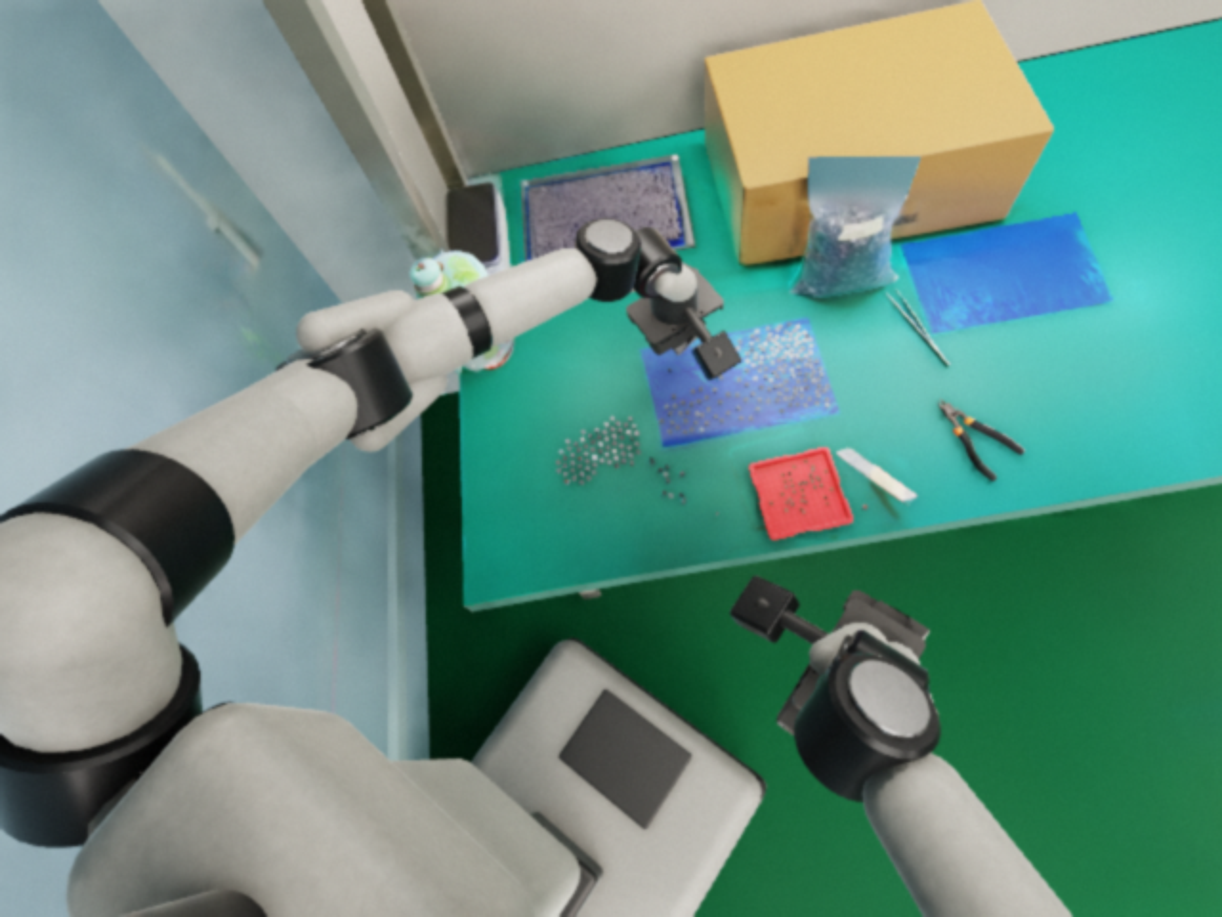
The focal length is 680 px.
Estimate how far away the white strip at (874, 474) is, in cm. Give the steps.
Physical size ≈ 9.9 cm
Opposite edges: (841, 451), (912, 500)
Size in the image = √((912 − 841)² + (500 − 451)²) = 86 px
Depth = focal length × physical size ÷ size in the image = 680 × 9.9 ÷ 86 = 78.3 cm
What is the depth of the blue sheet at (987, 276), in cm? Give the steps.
Physical size ≈ 23.7 cm
Opposite edges: (914, 290), (1095, 256)
Size in the image = √((1095 − 914)² + (290 − 256)²) = 184 px
Depth = focal length × physical size ÷ size in the image = 680 × 23.7 ÷ 184 = 87.6 cm
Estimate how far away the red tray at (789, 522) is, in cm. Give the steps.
Physical size ≈ 10.0 cm
Opposite edges: (760, 503), (839, 483)
Size in the image = √((839 − 760)² + (503 − 483)²) = 81 px
Depth = focal length × physical size ÷ size in the image = 680 × 10.0 ÷ 81 = 84.0 cm
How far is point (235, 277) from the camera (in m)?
1.07
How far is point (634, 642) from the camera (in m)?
1.51
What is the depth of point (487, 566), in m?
0.84
